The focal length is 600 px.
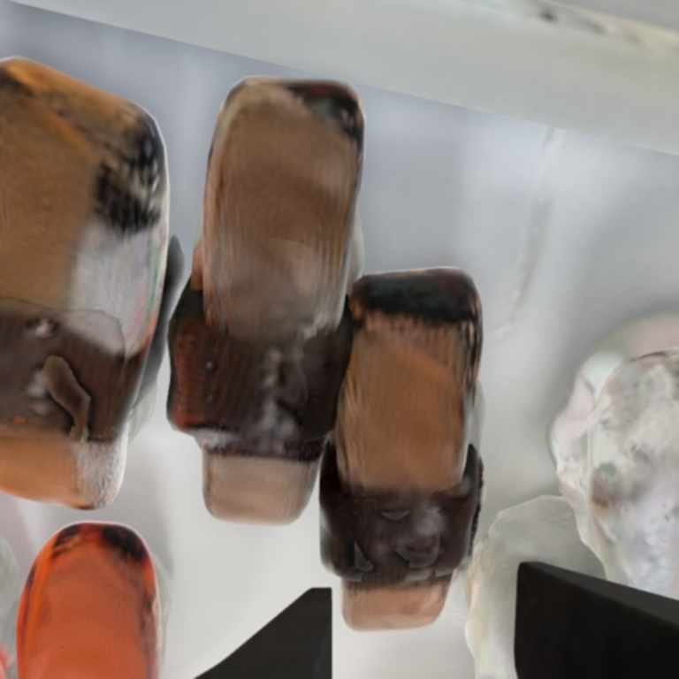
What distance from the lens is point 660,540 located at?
2.84 inches

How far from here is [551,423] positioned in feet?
0.34

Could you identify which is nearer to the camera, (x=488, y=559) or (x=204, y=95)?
(x=204, y=95)

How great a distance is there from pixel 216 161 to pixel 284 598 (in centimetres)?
9.9

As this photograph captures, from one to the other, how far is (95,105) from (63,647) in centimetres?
8.4

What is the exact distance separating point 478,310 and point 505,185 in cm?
2.3

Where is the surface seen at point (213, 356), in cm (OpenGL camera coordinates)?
(-1.5, -0.2, -7.2)

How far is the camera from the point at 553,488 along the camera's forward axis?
11.4cm

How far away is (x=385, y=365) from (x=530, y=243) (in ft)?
0.11

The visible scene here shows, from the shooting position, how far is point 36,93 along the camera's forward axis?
63mm

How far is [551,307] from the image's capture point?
0.314 ft

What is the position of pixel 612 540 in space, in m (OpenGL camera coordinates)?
(0.037, -0.027, -0.081)

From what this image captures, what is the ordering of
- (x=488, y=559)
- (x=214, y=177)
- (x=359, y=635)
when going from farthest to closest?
(x=359, y=635)
(x=488, y=559)
(x=214, y=177)

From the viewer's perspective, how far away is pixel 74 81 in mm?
65

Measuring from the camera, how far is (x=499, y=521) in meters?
0.11

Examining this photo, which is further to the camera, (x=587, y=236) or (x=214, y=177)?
(x=587, y=236)

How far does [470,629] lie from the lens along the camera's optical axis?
0.368 ft
